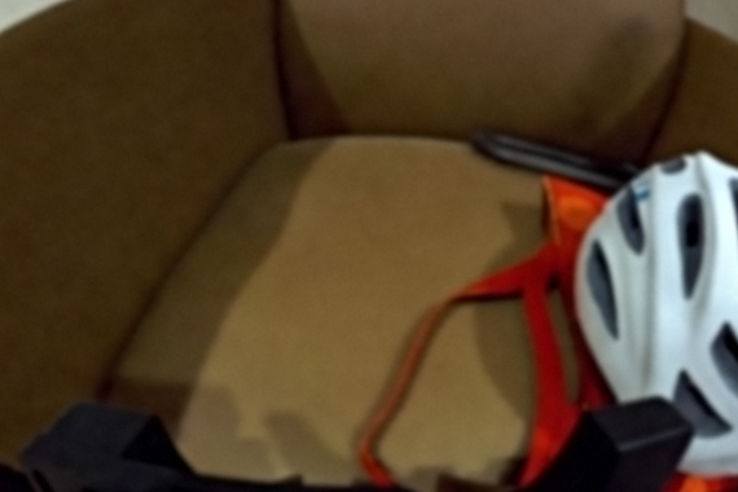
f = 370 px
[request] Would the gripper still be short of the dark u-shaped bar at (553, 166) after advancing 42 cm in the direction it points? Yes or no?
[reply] No
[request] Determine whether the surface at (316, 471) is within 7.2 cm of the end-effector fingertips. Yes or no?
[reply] Yes
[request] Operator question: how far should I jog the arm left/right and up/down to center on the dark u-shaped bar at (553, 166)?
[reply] 20.6 cm to the right, 13.5 cm up
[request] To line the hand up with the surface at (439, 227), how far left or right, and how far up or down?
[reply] 6.2 cm to the right, 7.3 cm up
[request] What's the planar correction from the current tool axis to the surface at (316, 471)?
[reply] 2.9 cm to the left, 3.1 cm down
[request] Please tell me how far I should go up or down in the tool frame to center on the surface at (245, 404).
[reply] 1.4 cm down
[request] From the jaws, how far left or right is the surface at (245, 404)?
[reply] 7.8 cm to the left
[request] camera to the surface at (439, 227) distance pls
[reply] 31.6 cm
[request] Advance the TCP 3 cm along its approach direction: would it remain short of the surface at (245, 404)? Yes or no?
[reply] Yes
